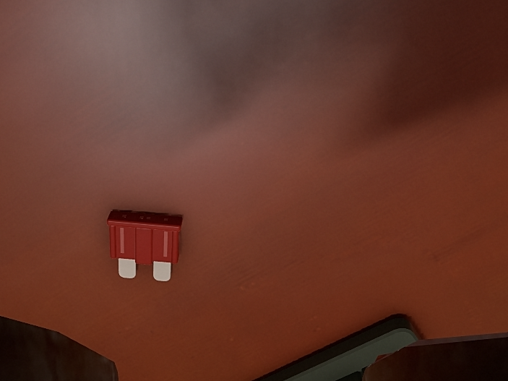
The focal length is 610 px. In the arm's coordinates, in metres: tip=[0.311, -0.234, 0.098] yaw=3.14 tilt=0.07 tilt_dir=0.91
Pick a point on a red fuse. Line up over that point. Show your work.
Red fuse: pixel (131, 241)
Going straight down, the gripper lands at: (246, 124)
Offset right in the image ~ -0.031 m
Offset up in the image ~ -0.032 m
Image right, in the arm's axes = (cos(yaw), sin(yaw)) = (cos(3.14), sin(3.14)) = (-1.000, 0.002)
Image up, in the arm's axes = (-sin(yaw), cos(yaw)) = (-0.002, -1.000)
Move = offset right * image right + offset up * image up = -0.031 * (-1.000, 0.002) + (-0.032) * (-0.002, -1.000) = (0.031, 0.032) m
Goal = tip + move = (0.311, -0.234) + (0.031, 0.032) = (0.342, -0.202) m
Distance to move = sqrt(0.031**2 + 0.032**2) = 0.045 m
Lined up to begin with (within 0.02 m)? 0.045 >= 0.02, so no
